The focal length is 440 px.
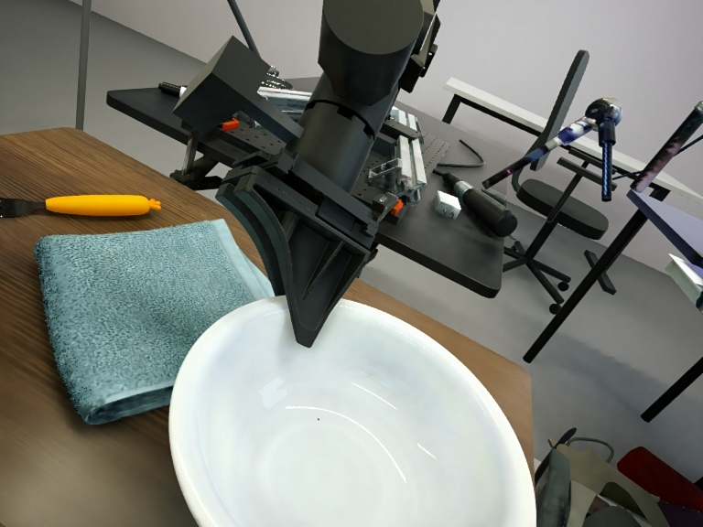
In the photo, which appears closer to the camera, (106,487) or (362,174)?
(106,487)

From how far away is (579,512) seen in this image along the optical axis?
71.9cm

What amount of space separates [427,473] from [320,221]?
0.18 m

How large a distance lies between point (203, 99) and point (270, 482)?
0.23 metres

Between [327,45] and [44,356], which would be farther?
[44,356]

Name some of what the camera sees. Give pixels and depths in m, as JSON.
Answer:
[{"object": "white charger", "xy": [445, 209], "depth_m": 0.684}, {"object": "fork", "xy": [80, 207], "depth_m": 0.413}]

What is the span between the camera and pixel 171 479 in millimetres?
255

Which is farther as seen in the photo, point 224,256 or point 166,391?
point 224,256

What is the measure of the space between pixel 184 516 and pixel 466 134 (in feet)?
4.45

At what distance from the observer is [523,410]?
1.389 ft

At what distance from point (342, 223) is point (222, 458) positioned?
0.534 ft

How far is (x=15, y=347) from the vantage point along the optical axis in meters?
0.29

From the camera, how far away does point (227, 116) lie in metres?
0.28

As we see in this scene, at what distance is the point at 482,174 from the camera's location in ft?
3.37

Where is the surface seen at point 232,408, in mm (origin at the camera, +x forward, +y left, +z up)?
(280, 75, -92)

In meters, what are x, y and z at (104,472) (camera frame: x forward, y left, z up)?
(0.245, 0.136, -0.116)

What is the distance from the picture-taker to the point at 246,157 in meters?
0.29

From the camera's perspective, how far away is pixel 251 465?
0.891ft
